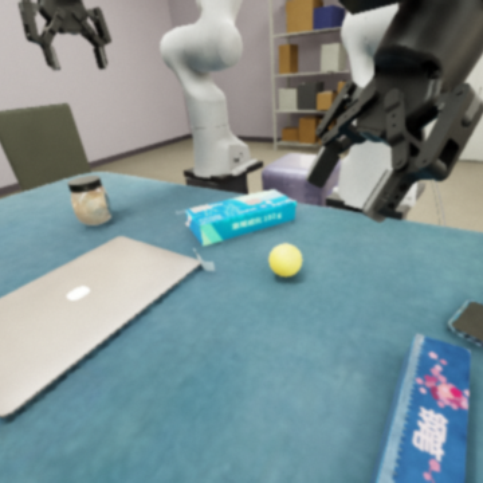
The jar at (99,201) is roughly 74 mm across.
Relative to the camera, the jar at (99,201) sits at a depth of 662 mm.
Looking through the camera, the silver laptop is about 345 mm away.
Between the jar at (99,201) and the blue box at (435,427), the distance is 682 mm.
The yellow ball sits 452 mm from the camera.
